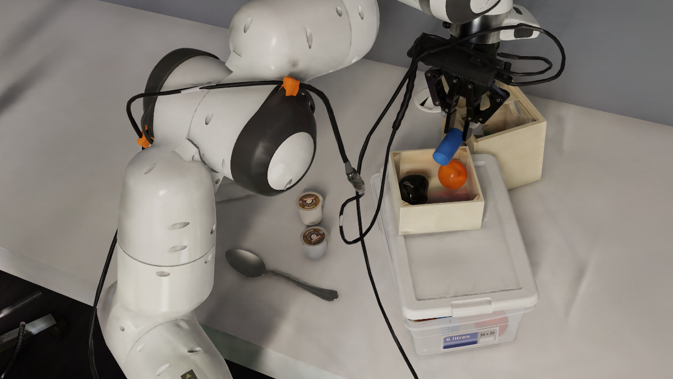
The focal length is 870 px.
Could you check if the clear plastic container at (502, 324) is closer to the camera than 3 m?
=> Yes
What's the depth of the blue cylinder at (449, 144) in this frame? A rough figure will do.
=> Around 1.4 m.
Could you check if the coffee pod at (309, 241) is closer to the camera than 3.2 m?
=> Yes
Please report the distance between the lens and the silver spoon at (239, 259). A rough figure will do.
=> Maybe 1.5 m.
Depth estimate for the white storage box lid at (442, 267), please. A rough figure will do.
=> About 1.3 m.
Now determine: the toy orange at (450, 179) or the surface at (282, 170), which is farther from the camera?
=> That's the toy orange at (450, 179).
